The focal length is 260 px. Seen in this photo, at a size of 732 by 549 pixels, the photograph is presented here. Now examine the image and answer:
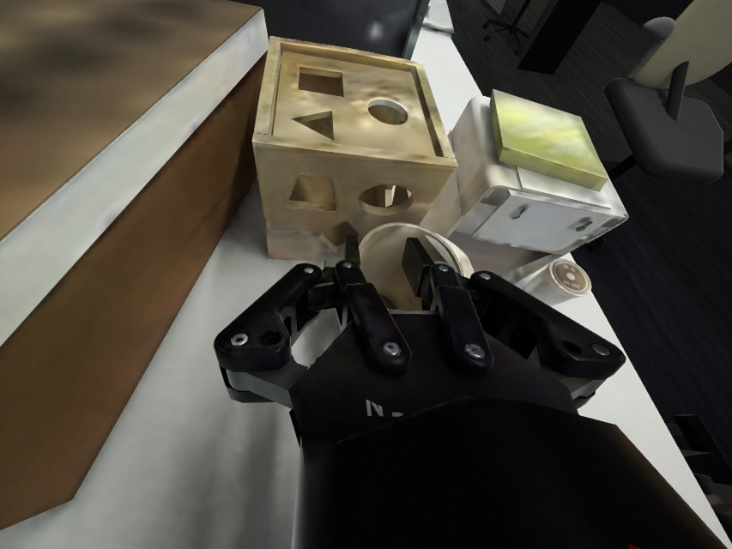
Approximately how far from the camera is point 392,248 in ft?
0.746

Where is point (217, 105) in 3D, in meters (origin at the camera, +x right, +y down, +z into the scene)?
(-0.123, -0.138, 0.199)

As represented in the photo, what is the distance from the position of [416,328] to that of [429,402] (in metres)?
0.029

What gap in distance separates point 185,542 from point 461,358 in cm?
23.3

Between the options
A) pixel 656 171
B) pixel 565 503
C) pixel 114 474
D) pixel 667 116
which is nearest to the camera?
pixel 565 503

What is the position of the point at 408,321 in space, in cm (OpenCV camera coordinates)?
(1.5, 1.8, 10.0)

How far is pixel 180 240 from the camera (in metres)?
0.199

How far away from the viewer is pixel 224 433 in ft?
0.642

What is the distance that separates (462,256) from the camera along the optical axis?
0.720 feet

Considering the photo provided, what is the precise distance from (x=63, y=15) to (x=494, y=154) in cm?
35.4

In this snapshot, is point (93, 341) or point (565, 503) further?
point (93, 341)

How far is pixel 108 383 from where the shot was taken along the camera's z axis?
0.528 feet

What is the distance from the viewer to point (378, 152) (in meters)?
0.177

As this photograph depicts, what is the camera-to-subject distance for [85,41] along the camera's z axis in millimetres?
167

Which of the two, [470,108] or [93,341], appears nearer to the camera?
[93,341]

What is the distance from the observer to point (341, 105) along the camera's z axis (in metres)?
0.201

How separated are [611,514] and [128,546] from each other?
269 mm
